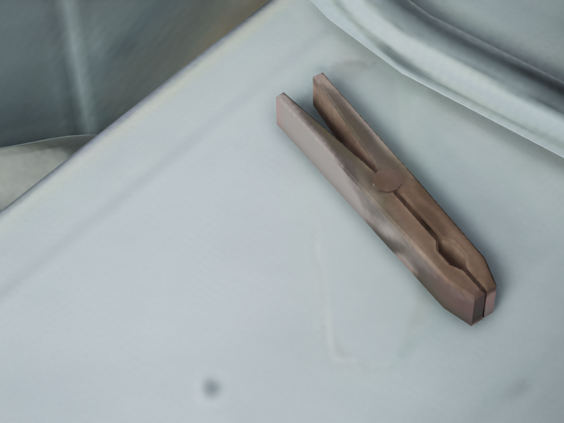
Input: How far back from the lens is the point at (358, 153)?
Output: ~337 mm.
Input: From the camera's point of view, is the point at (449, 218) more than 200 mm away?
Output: Yes.
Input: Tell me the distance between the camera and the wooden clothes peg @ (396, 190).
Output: ~326 mm.
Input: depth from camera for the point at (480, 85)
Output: ~337 mm.
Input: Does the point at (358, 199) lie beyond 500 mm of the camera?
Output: No.
